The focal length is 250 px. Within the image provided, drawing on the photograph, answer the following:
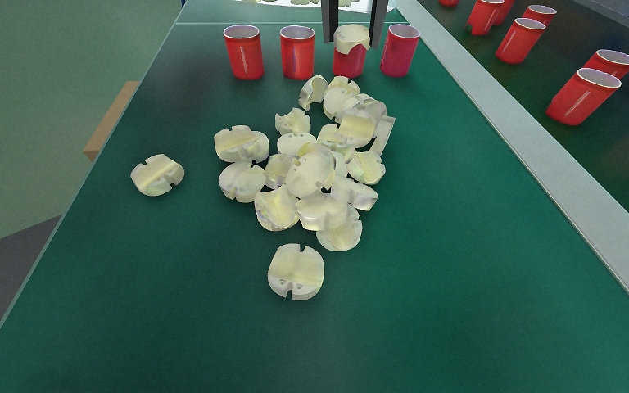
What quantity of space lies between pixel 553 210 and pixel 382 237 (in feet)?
0.371

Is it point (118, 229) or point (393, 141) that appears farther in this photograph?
point (393, 141)

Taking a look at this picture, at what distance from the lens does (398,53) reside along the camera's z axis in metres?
0.231

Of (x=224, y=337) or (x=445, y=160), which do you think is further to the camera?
(x=445, y=160)

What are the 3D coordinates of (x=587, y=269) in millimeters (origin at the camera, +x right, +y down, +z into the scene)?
(147, 39, 135)

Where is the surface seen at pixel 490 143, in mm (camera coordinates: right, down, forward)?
(136, -41, 194)

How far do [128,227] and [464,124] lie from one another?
9.79 inches

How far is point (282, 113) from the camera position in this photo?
207 millimetres

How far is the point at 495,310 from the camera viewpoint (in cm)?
12.1

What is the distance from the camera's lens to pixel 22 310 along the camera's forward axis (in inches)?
4.46

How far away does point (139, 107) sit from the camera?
20.5cm

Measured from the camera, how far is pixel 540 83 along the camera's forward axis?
26.6 centimetres

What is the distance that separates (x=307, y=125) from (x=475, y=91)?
0.167 metres

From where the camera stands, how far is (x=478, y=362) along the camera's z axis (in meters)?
0.108

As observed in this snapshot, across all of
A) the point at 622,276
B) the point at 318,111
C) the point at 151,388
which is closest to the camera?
the point at 151,388

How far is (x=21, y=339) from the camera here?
0.107m

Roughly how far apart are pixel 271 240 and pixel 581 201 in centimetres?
19.6
